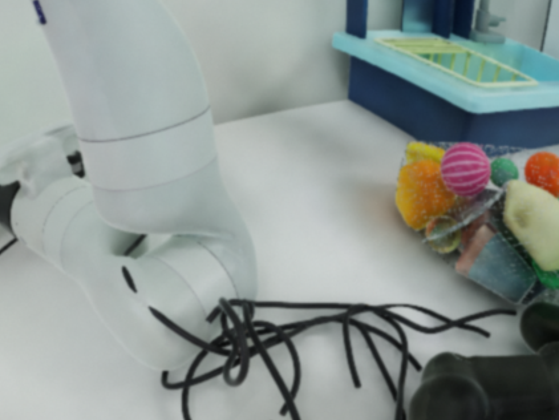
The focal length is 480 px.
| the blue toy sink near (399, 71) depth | 561mm |
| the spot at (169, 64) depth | 214mm |
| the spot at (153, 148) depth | 222mm |
